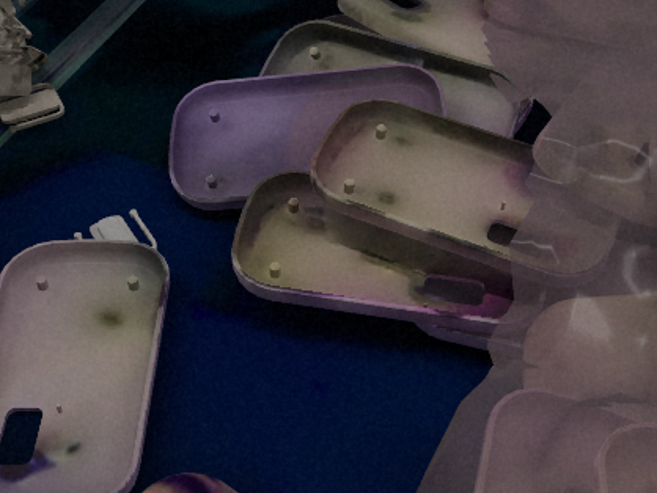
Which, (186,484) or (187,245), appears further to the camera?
(187,245)

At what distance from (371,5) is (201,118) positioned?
79 millimetres

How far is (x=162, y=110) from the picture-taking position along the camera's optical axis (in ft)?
1.194

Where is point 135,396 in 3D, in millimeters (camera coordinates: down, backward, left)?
(39, -280, 50)

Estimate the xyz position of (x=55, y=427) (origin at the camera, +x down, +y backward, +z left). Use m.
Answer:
(0.046, -0.274, 0.070)

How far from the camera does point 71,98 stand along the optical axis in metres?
0.369

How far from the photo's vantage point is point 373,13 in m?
0.376

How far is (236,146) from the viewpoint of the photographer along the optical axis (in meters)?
0.339

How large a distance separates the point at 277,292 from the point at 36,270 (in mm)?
76

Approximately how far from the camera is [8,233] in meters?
0.325

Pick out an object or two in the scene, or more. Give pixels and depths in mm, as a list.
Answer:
- loose plastic shell (101, 327): 296 mm

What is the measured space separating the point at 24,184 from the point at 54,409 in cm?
9.1

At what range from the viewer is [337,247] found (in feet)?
0.994

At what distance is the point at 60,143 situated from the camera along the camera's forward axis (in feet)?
1.157

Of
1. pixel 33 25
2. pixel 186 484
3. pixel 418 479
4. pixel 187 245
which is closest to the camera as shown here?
pixel 186 484

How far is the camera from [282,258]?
0.982 ft

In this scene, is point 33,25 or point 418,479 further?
point 33,25

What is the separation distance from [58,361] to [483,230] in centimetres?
12.2
